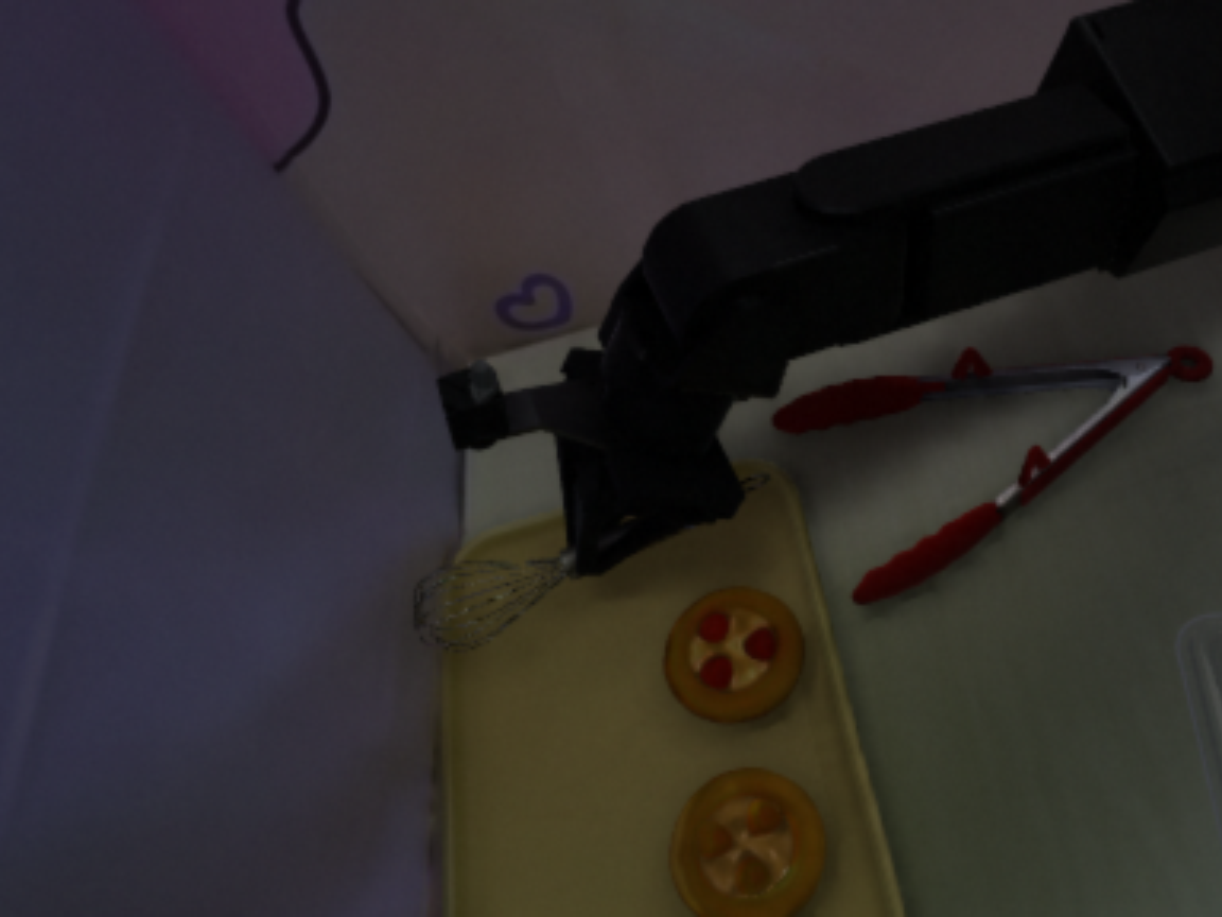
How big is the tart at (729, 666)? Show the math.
Physical size ≈ 7.2 cm
Edges: (711, 722), (756, 589)
Size in the image = √((756 − 711)² + (722 − 589)²) = 140 px
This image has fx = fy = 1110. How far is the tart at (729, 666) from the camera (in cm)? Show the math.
Depth = focal length × physical size ÷ size in the image = 1110 × 7.2 ÷ 140 = 57.1 cm
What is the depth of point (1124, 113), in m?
0.491
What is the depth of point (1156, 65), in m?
0.495
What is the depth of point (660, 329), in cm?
50.1
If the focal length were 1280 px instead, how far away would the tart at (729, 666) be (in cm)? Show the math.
Depth = focal length × physical size ÷ size in the image = 1280 × 7.2 ÷ 140 = 65.8 cm
